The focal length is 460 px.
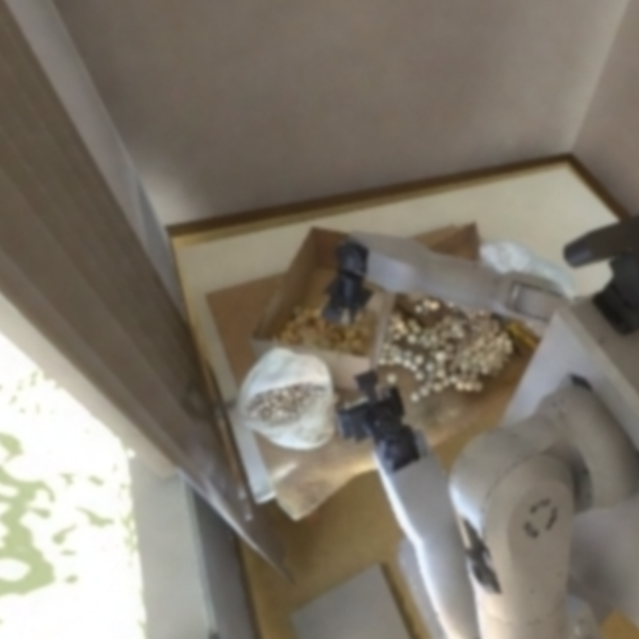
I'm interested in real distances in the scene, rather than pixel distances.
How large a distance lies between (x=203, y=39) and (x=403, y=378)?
157.1 centimetres

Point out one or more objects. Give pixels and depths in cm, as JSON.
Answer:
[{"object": "plastic bag", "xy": [321, 415], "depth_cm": 106.6}, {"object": "brown fringed cloth", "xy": [460, 405], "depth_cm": 114.0}]

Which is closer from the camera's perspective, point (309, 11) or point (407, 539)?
point (407, 539)

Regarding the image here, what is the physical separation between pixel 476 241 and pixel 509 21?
147.2 centimetres

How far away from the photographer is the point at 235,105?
2.216 metres

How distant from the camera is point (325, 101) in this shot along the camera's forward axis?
2257 millimetres

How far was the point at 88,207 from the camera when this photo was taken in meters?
0.942

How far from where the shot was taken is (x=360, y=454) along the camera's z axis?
1.113 meters

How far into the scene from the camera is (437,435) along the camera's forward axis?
1113 mm

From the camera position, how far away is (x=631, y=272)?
418 millimetres

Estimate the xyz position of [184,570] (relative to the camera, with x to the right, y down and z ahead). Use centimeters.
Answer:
(-26.7, 61.4, 131.9)

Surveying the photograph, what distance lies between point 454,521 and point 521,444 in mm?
325

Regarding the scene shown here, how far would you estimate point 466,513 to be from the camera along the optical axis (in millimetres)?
480

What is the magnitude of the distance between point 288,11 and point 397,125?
0.724m

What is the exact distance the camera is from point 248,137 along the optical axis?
92.32 inches

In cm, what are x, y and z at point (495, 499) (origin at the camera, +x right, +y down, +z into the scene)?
(18.4, 18.1, 43.3)
